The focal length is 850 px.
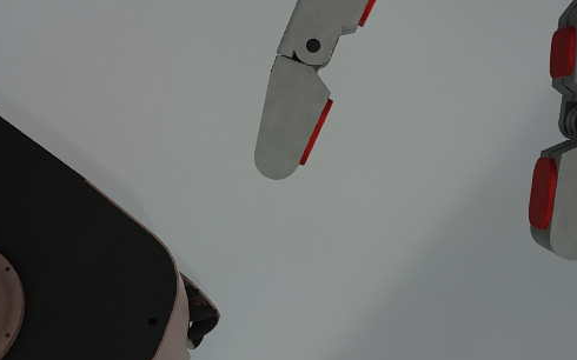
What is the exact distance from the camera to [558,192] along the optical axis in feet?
1.153

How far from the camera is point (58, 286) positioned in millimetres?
1094

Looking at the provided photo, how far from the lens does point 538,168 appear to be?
0.374m

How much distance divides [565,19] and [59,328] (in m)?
0.852

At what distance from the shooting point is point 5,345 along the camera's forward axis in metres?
1.047

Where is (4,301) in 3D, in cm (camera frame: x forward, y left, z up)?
(105.5, 35.5, -15.2)

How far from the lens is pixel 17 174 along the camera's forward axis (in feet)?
3.837

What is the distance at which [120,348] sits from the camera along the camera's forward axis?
1055 mm

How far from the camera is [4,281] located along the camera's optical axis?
1080mm

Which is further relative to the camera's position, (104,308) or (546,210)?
(104,308)

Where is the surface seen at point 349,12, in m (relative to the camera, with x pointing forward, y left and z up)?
(0.349, -0.025, 0.069)

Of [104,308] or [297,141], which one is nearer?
[297,141]

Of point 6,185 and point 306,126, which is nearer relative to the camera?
point 306,126

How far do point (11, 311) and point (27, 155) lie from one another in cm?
23.1

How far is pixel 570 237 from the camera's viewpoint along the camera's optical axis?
35.2 centimetres

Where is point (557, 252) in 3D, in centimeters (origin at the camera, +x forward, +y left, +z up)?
(35.3, -11.2, -3.0)

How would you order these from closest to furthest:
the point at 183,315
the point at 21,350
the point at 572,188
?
1. the point at 572,188
2. the point at 21,350
3. the point at 183,315

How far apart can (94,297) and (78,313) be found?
0.095ft

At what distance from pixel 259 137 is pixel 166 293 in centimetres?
76.4

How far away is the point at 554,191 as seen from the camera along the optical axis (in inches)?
13.90

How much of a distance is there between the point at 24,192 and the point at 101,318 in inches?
8.61

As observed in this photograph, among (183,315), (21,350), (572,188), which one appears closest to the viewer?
(572,188)

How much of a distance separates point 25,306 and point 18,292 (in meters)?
0.021
